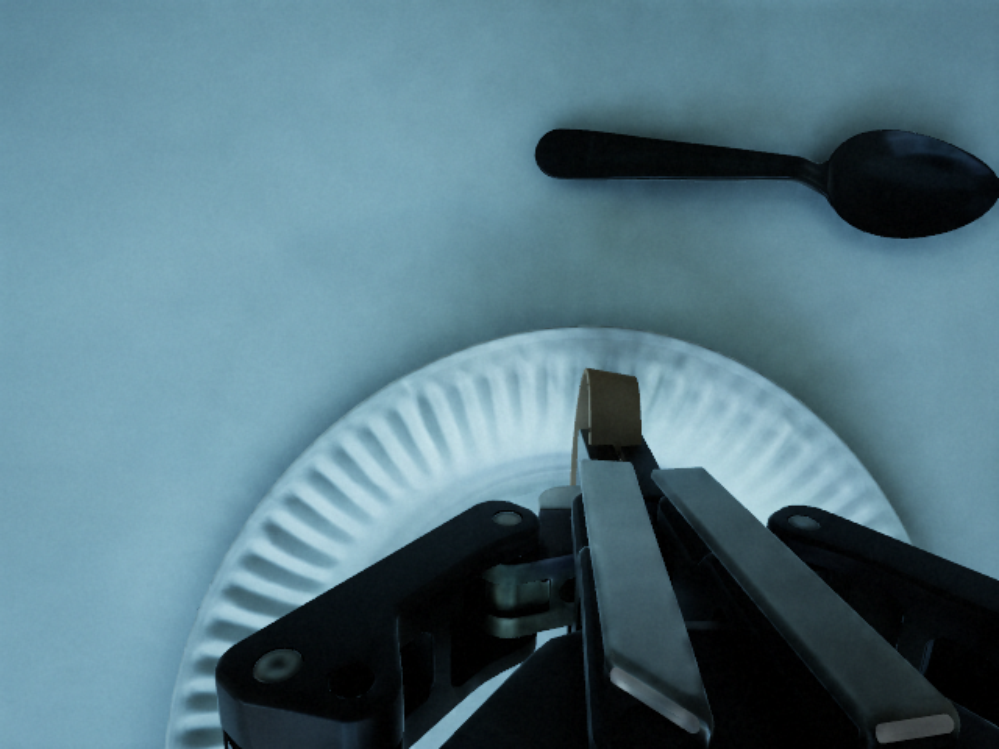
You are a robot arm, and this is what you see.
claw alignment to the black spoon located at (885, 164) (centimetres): 11.0 to the right; 7.4 up
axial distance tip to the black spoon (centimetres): 9.2
